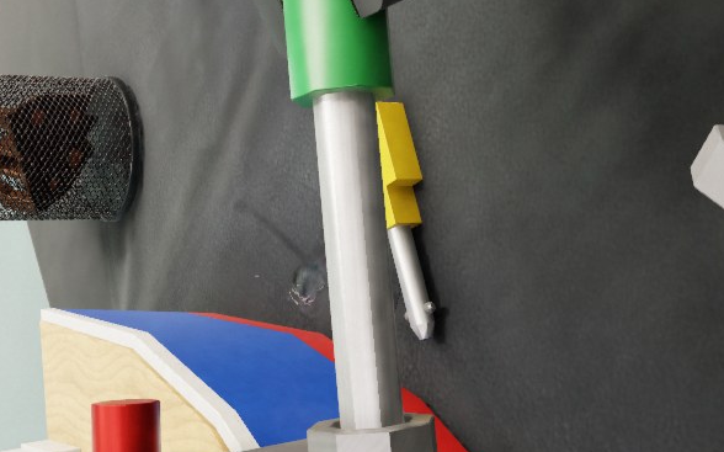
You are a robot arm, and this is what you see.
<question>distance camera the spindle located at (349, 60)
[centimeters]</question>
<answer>17.8 cm</answer>
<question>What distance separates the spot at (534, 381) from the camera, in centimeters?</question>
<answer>28.4 cm</answer>
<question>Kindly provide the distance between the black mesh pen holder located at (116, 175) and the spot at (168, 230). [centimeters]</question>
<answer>6.1 cm</answer>
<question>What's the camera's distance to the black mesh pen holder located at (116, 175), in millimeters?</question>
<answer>525 mm</answer>
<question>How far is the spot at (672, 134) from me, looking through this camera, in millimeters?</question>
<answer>243 mm</answer>
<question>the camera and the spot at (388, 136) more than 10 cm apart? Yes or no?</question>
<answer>yes</answer>
